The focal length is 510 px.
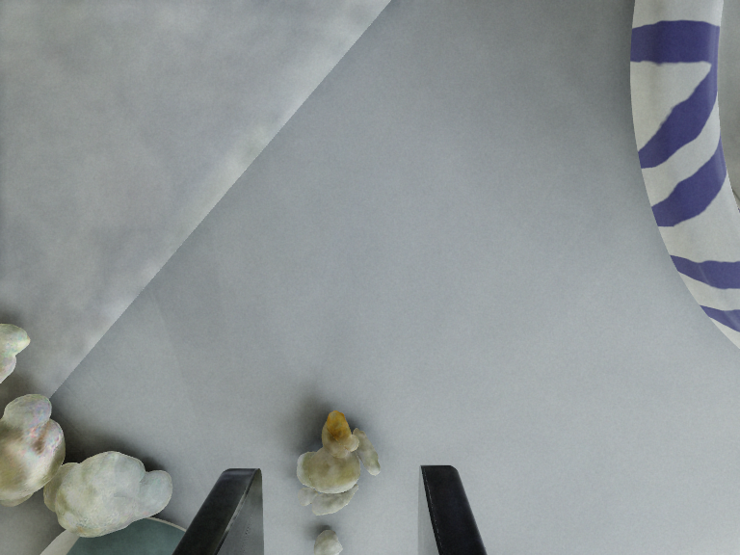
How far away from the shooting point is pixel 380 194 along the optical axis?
0.117m

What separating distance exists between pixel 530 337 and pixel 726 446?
0.213ft

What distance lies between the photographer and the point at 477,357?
0.427 ft

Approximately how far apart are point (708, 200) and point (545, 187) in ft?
0.128

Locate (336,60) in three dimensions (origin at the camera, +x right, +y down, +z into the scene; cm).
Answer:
(-0.7, -4.5, 10.7)

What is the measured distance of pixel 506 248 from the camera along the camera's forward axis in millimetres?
121

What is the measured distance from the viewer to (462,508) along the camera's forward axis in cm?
7.7

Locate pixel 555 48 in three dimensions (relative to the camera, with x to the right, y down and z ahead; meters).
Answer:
(0.039, -0.048, 0.108)

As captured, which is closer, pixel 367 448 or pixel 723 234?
pixel 723 234

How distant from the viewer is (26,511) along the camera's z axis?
0.473ft

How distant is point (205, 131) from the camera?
110 mm

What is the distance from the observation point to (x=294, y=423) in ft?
0.445

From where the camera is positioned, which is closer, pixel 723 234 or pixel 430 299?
pixel 723 234

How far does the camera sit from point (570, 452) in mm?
139

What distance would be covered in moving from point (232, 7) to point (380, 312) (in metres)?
0.073

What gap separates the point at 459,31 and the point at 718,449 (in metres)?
0.128

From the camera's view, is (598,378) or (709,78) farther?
(598,378)
